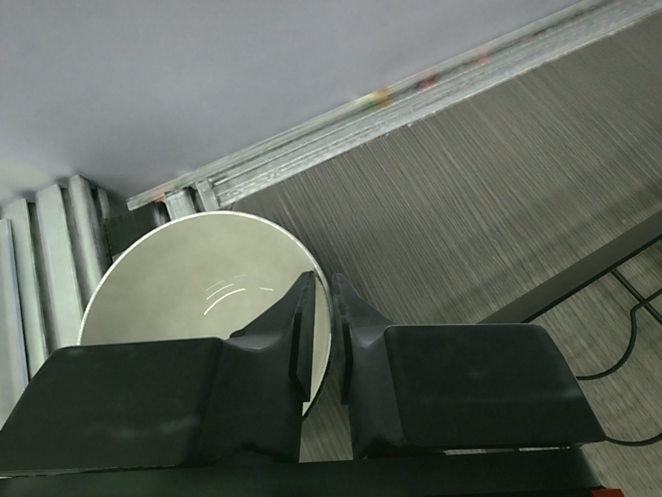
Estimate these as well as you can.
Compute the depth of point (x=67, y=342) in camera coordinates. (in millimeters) ~200 mm
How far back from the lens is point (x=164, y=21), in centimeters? ~18.0 cm
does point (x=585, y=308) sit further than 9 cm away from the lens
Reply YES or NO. YES
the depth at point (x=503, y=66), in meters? ~0.277 m
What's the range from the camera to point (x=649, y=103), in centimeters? ~22.5 cm
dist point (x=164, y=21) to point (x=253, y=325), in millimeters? ~211 mm
